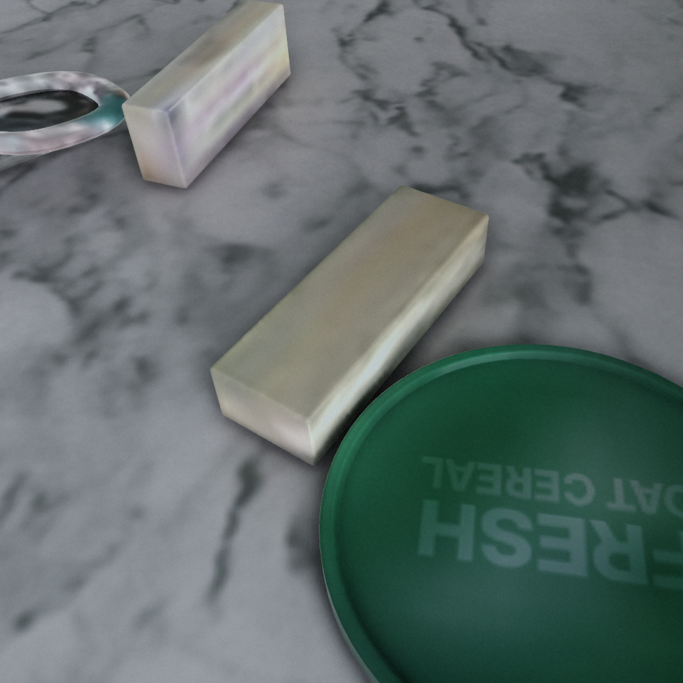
Operator: quick check: the surface at 327,27 or the wooden block at 333,351 closer to cam?
Robot: wooden block at 333,351
Operator: Taking 9.7 cm as the threshold, is the surface at 117,298 beyond it from the camera?
Robot: yes
Operator: what is distance of the surface at 395,447 to the camera
Use cm. Leave out the unit.
Robot: 14.4
Operator: Please compute the straight-line distance between the wooden block at 333,351 and the surface at 441,213. Use cm. Leave out the unit.
Robot: 5.1
Operator: Give an estimate of the distance between the surface at 395,447 and the surface at 324,215. Use cm. Leave out the unit.
Robot: 8.4
Operator: Compared with the surface at 441,213, is the surface at 263,332 closer to the camera?
Robot: yes
Operator: Along the viewing direction, how far away is the surface at 324,215? Use cm. Leave out the unit.
Robot: 20.5
Operator: the depth at the surface at 647,261? Use cm. Leave out the unit.
Robot: 18.5
